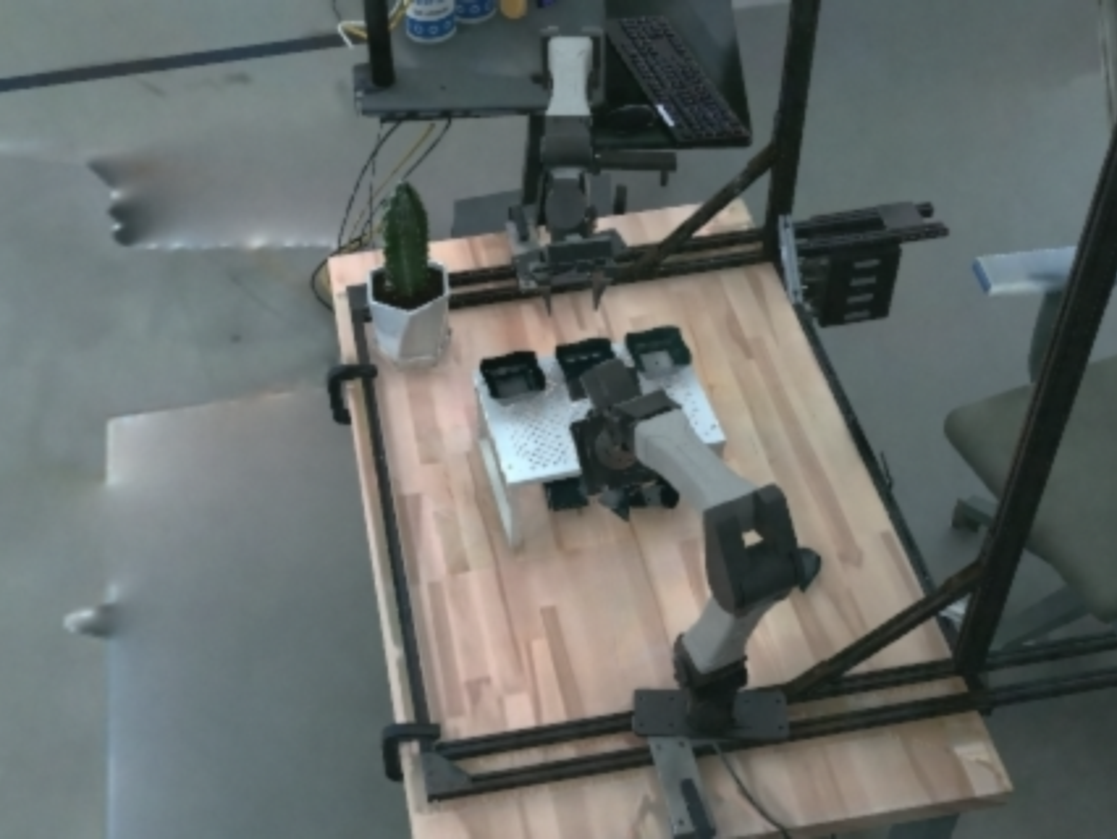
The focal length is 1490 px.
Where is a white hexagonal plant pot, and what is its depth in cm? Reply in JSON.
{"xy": [399, 292], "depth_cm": 238.5}
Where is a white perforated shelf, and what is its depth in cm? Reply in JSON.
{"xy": [494, 415], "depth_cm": 217.1}
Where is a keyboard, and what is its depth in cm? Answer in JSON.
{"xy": [646, 61], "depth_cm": 291.4}
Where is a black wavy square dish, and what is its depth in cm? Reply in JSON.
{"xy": [502, 363], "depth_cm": 220.9}
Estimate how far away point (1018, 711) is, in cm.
291.4
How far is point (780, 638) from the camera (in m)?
2.064
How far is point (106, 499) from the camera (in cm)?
342.0
